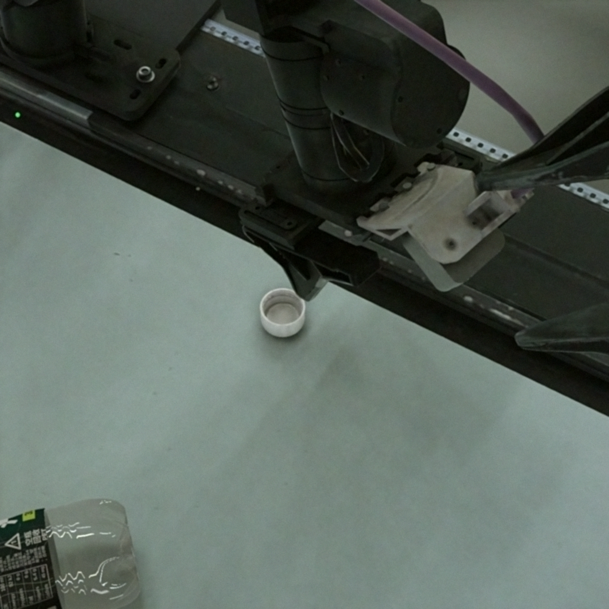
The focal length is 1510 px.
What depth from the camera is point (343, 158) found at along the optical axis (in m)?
0.826

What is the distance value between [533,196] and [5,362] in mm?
387

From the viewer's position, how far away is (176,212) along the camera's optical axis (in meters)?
1.065

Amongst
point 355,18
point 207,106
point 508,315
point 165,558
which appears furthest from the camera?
point 207,106

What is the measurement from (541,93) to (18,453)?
47.1 cm

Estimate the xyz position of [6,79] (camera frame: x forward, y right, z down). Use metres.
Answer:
(1.134, -0.224, -0.170)

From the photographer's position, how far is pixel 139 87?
110.6 cm

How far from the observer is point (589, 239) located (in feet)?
3.454

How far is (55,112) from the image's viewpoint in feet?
3.744

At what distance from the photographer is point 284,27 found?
80.9 cm

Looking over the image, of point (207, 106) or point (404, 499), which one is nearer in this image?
point (404, 499)

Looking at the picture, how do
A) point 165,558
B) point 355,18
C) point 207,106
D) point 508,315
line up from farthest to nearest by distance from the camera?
point 207,106
point 508,315
point 165,558
point 355,18

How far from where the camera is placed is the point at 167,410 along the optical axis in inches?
38.50

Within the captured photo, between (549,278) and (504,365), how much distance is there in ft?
0.221

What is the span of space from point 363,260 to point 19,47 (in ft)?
1.286

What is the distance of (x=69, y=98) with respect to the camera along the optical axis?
1.122 m

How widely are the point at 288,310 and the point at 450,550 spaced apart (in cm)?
20.1

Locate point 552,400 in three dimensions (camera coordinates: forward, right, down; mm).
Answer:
(983, 162, 63)

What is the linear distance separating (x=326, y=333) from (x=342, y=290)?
0.036 meters

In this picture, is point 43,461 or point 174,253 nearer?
point 43,461

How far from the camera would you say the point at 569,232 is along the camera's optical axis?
1056mm

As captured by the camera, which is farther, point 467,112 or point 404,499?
point 467,112

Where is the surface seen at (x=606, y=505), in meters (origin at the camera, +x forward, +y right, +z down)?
(0.942, 0.189, 0.126)
